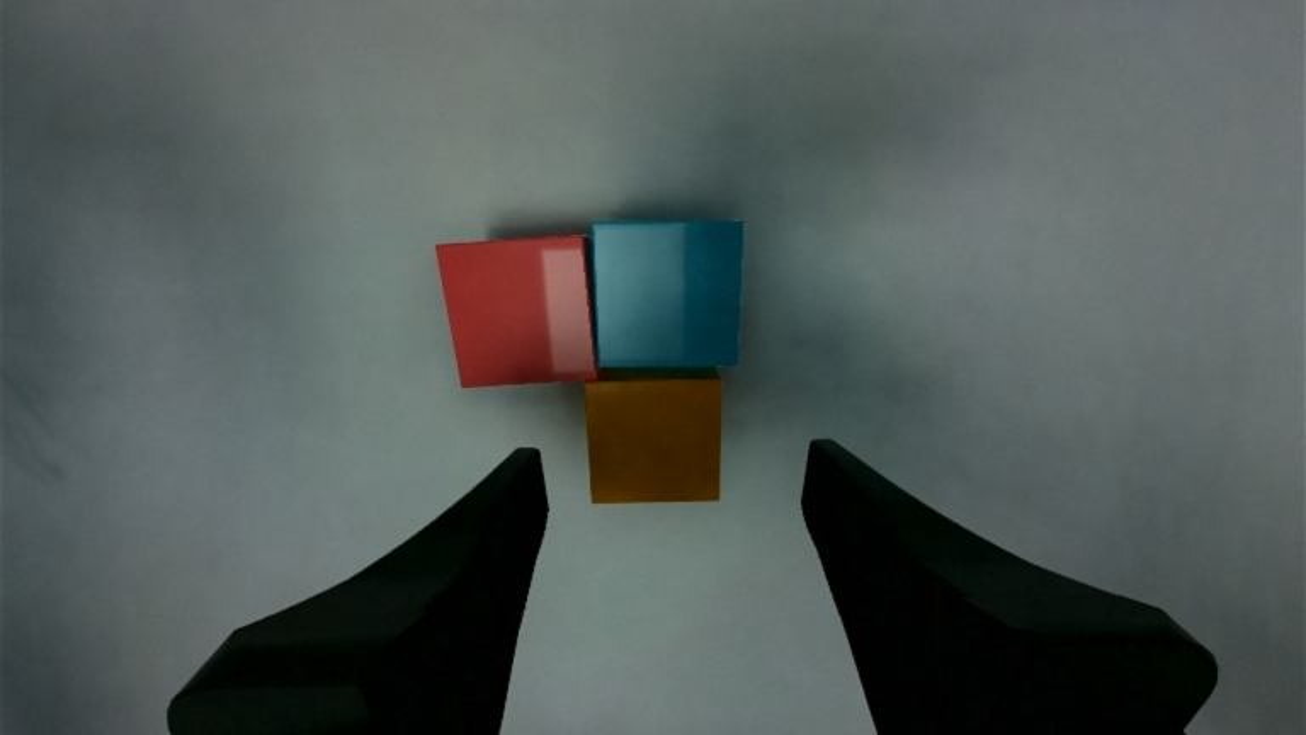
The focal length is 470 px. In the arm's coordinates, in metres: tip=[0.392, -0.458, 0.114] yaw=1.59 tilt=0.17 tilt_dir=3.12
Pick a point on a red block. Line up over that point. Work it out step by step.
Red block: pixel (497, 339)
Where the gripper would land: (671, 444)
Error right in the image ≈ -0.048 m
Error up in the image ≈ 0.033 m
Image right, in the arm's axes = (cos(yaw), sin(yaw)) = (cos(1.59), sin(1.59)) = (-0.019, 1.000)
Image up, in the arm's axes = (-sin(yaw), cos(yaw)) = (-1.000, -0.019)
Move = error right × image right + error up × image up = -0.048 × (-0.019, 1.000) + 0.033 × (-1.000, -0.019) = (-0.032, -0.049) m
Goal = tip + move = (0.392, -0.458) + (-0.032, -0.049) = (0.360, -0.507) m
Distance to move = √((-0.032)² + (-0.049)²) = 0.059 m
Lined up to begin with (within 0.02 m)? 0.059 ≥ 0.02, so no
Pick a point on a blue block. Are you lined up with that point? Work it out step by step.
Blue block: pixel (692, 312)
Where the gripper would land: (671, 444)
Error right in the image ≈ 0.007 m
Error up in the image ≈ 0.040 m
Image right, in the arm's axes = (cos(yaw), sin(yaw)) = (cos(1.59), sin(1.59)) = (-0.019, 1.000)
Image up, in the arm's axes = (-sin(yaw), cos(yaw)) = (-1.000, -0.019)
Move = error right × image right + error up × image up = 0.007 × (-0.019, 1.000) + 0.040 × (-1.000, -0.019) = (-0.040, 0.006) m
Goal = tip + move = (0.392, -0.458) + (-0.040, 0.006) = (0.352, -0.452) m
Distance to move = √((-0.040)² + 0.006²) = 0.040 m
Lined up (within 0.02 m)? 0.040 ≥ 0.02, so no
